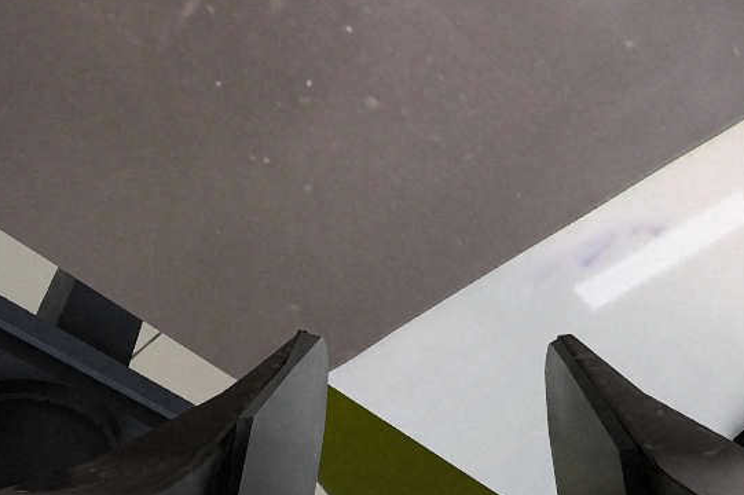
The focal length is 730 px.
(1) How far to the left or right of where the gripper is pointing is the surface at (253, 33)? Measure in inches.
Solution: left by 2.3
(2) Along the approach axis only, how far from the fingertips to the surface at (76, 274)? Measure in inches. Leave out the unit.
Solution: 4.2
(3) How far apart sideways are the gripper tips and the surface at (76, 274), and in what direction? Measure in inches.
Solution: left by 5.7
